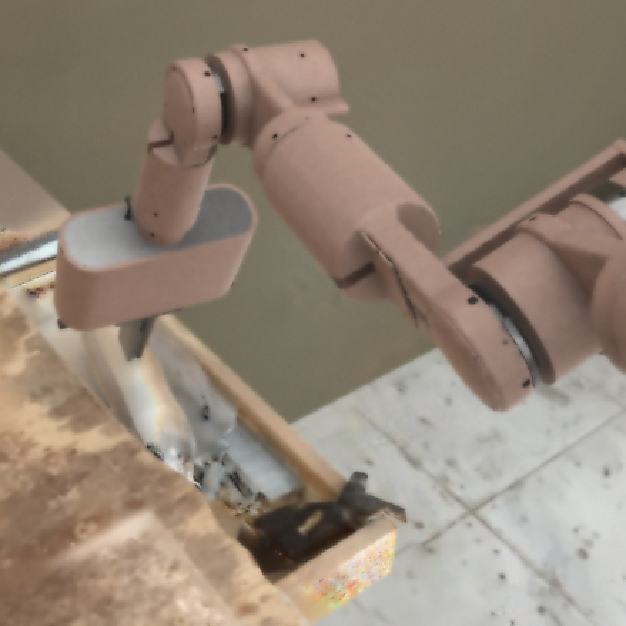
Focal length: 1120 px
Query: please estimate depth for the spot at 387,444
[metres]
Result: 2.13 m
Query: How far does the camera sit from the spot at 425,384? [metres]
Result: 2.26 m
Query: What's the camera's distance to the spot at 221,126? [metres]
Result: 0.72 m
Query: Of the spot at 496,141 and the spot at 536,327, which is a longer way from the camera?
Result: The spot at 496,141
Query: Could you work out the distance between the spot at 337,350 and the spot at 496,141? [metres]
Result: 0.48 m
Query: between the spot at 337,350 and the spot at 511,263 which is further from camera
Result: The spot at 337,350
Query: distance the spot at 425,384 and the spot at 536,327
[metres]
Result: 1.76 m
